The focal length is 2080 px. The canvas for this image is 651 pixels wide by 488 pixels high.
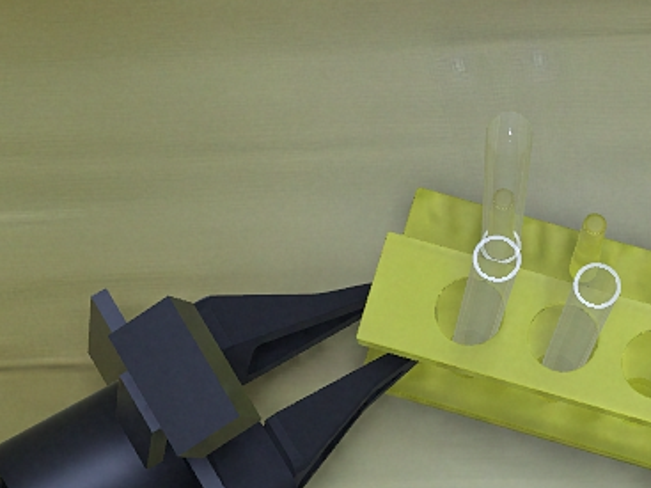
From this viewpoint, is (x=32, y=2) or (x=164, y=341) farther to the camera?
(x=32, y=2)

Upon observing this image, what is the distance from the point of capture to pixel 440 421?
0.771m

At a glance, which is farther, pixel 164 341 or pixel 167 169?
pixel 167 169

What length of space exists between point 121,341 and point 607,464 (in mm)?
227

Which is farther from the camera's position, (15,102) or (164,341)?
(15,102)

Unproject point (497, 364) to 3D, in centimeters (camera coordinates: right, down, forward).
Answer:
(5.7, 4.0, 68.4)

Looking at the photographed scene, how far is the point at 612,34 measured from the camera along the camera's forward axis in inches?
31.64

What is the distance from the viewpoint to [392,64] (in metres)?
0.806

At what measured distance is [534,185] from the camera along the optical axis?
79.1 centimetres

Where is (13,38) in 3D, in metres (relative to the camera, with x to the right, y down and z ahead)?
(-0.123, -0.081, 0.818)

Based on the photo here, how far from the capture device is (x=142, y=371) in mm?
613

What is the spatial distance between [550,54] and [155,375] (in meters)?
0.261

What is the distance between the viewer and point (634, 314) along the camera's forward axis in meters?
0.685

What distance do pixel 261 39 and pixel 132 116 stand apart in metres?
0.059

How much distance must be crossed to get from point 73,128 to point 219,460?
187 mm

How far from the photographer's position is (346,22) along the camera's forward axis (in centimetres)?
81.1

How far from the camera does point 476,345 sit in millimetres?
686

